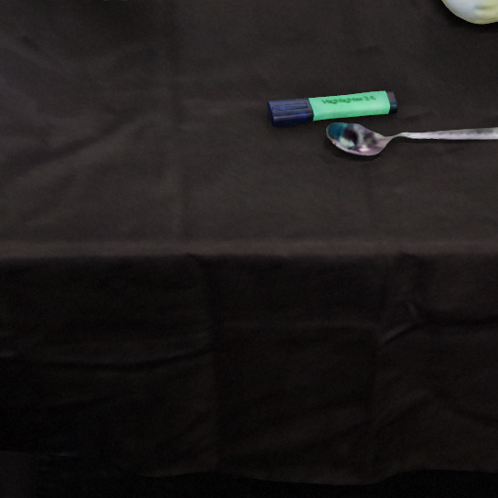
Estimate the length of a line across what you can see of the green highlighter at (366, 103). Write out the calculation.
Actual size ≈ 8.0 cm
Opposite edges: (311, 108), (397, 101)
Apparent size = √((397 - 311)² + (108 - 101)²) = 86 px
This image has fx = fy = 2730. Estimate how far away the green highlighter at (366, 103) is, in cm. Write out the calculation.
Depth = focal length × actual size / apparent size = 2730 × 8.0 / 86 = 254.0 cm
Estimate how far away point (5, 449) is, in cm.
253.3
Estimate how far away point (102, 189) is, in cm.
244.0
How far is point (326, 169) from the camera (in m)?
2.466
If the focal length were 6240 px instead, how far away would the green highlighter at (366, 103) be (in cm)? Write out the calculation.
Depth = focal length × actual size / apparent size = 6240 × 8.0 / 86 = 580.5 cm
